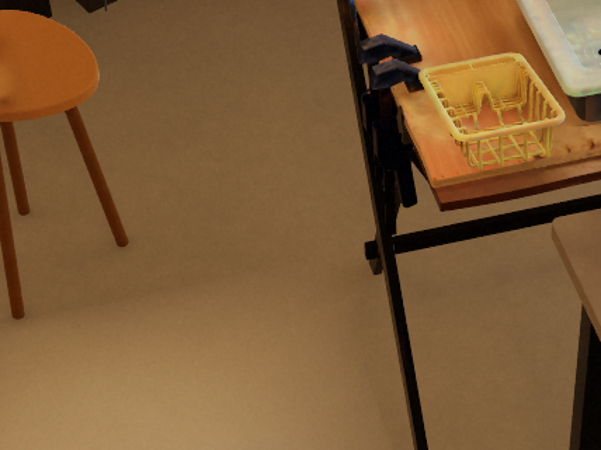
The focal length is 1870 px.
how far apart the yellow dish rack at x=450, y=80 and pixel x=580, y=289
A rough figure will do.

approx. 32 centimeters

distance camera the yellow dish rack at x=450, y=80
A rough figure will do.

approx. 226 centimeters

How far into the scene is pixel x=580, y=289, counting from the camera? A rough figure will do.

approx. 209 centimeters

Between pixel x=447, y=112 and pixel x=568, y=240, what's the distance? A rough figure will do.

approx. 23 centimeters

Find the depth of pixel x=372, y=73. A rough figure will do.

approx. 227 centimeters

